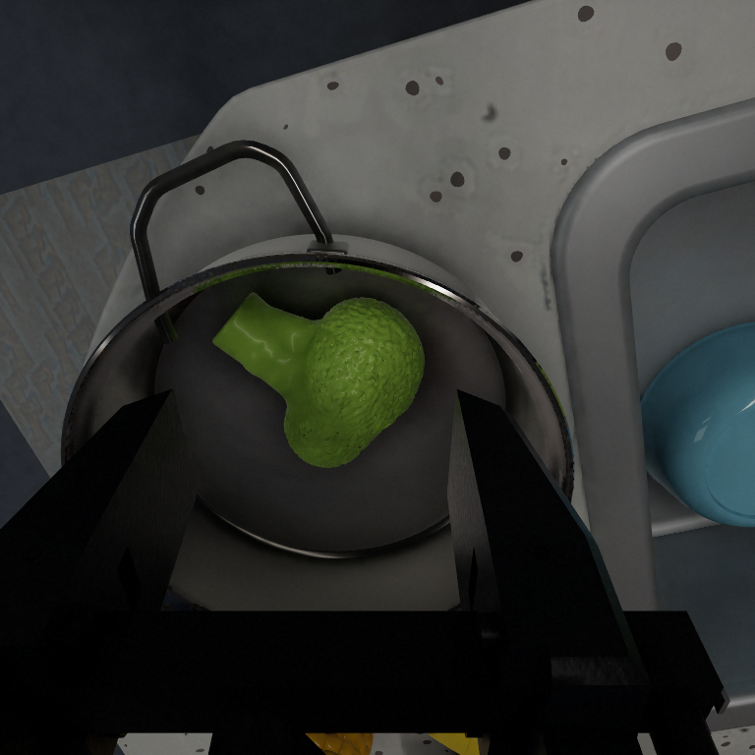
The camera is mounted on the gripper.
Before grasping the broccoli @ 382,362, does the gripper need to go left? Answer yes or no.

no

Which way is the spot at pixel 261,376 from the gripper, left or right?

left

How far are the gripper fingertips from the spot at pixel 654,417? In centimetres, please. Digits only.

14.9

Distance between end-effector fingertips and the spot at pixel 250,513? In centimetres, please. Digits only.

5.8

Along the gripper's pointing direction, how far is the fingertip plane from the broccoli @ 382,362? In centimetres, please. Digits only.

1.3

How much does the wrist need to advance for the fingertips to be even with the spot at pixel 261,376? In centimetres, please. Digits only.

1.8

